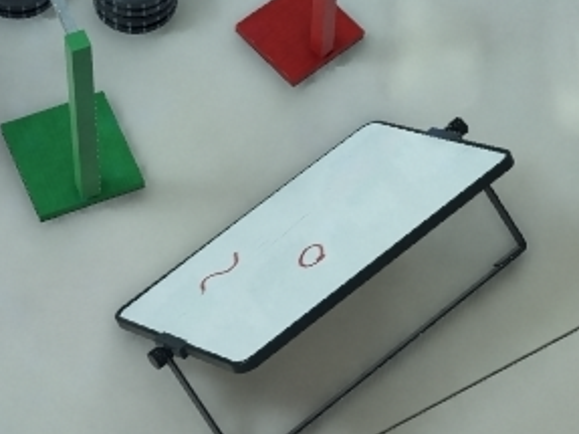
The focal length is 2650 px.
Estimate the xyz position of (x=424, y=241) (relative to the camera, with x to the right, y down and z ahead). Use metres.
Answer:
(0.109, 0.020, 2.142)

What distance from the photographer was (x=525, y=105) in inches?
87.10

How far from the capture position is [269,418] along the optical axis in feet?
6.745

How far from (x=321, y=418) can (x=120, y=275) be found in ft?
0.668

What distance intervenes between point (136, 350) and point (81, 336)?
0.045m

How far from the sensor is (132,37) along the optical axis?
7.339ft

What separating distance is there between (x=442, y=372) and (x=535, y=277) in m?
0.116

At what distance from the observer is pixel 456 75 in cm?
222.6

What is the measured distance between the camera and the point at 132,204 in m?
2.152

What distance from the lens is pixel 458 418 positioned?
6.759ft

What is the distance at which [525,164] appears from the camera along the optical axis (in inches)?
85.92

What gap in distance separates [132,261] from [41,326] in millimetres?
92

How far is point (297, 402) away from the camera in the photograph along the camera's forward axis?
6.771 feet

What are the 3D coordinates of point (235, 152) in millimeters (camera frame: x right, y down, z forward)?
(-45, -53, 2181)

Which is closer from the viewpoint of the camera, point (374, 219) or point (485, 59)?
point (374, 219)

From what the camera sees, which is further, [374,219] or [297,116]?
[297,116]

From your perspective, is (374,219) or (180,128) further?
(180,128)
